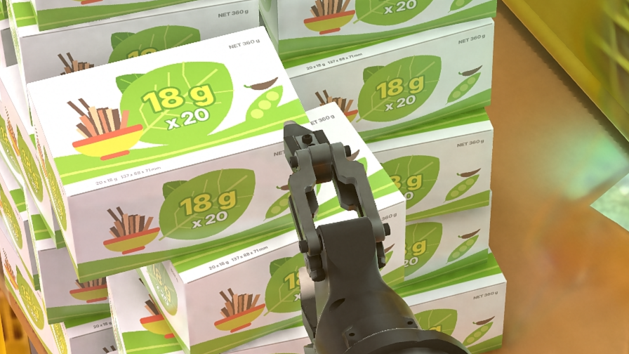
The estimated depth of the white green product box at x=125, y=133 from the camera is 118 centimeters.
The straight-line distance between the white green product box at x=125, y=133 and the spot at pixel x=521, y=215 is 51 centimeters.
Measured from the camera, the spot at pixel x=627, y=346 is 153 centimeters away.
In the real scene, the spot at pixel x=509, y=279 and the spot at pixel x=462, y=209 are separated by 17 centimeters, point to point.
